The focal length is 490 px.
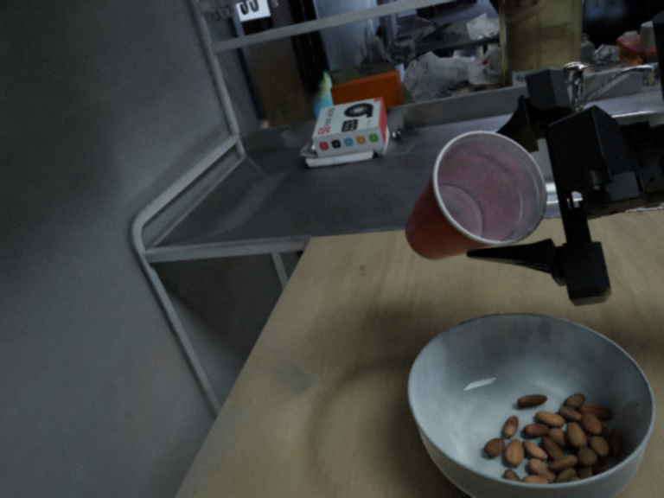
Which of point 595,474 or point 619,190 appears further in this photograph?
point 595,474

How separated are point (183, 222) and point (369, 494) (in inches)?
30.73

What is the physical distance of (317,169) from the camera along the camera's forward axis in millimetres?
1150

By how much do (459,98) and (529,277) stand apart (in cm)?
71.2

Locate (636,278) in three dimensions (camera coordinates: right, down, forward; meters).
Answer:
(0.351, 0.034, 0.561)

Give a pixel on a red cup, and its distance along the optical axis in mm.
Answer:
(487, 192), 451 mm

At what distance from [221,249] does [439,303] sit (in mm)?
461

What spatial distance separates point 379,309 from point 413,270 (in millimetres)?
93

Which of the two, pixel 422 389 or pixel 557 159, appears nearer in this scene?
pixel 557 159

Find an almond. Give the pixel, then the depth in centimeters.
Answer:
(594, 411), 40.7 centimeters

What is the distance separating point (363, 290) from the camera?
2.177 ft

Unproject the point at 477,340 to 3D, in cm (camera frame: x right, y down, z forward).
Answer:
(14.0, 8.8, 46.8)

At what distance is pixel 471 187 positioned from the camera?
0.461m

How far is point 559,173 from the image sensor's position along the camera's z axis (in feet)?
1.059

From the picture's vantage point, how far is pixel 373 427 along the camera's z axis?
46.4cm

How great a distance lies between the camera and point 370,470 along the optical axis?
1.396ft

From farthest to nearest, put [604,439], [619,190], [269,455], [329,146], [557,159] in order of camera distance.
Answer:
[329,146] → [269,455] → [604,439] → [557,159] → [619,190]

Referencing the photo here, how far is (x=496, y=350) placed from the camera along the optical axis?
47.1 centimetres

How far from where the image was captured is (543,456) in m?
0.387
